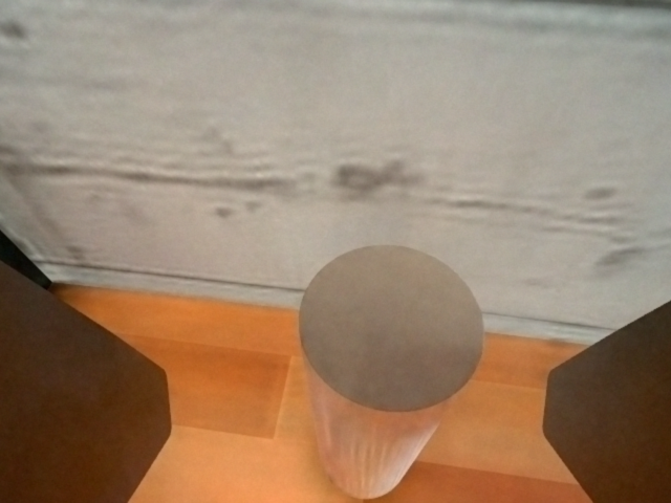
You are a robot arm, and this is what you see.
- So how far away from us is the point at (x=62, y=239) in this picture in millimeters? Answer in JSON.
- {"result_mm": 152}
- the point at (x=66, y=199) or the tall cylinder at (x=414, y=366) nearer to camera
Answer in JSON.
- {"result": "tall cylinder at (x=414, y=366)"}
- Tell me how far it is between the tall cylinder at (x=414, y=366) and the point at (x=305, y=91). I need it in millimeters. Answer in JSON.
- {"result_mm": 62}
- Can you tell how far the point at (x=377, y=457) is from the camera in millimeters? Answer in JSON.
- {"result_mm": 82}
